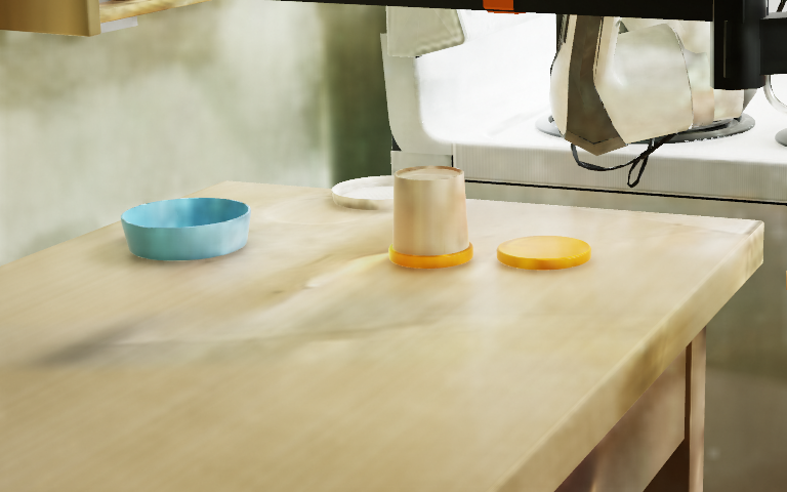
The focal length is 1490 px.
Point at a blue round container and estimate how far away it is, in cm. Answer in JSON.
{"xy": [198, 236], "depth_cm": 117.4}
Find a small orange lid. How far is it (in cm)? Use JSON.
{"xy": [519, 254], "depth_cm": 113.4}
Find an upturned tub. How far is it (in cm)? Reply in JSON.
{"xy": [432, 226], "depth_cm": 113.1}
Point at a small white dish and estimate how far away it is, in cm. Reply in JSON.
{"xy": [354, 195], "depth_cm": 137.9}
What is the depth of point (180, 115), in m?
1.416
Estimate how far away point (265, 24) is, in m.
1.539
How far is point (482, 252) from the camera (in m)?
1.179
